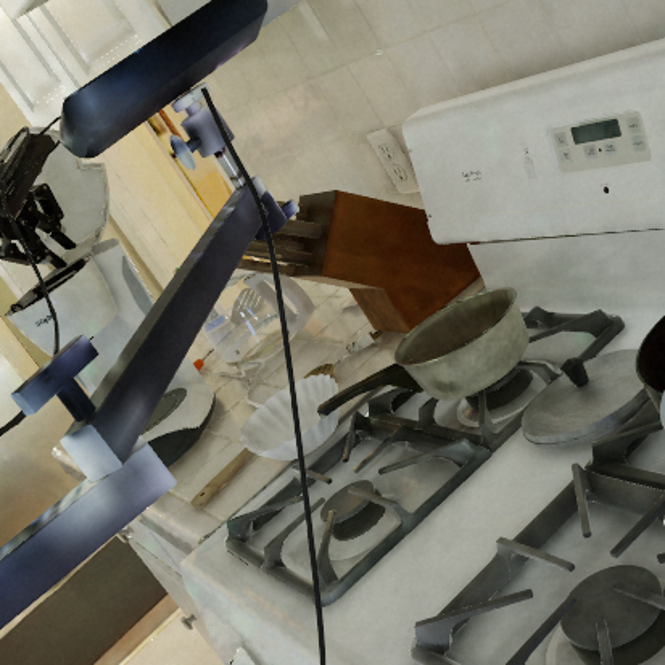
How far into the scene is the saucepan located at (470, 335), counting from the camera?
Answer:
49.5 inches
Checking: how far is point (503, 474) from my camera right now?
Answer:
40.2 inches
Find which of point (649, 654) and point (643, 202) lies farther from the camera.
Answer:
point (643, 202)
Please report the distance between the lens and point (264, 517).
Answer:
48.1 inches
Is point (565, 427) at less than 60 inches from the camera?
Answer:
yes
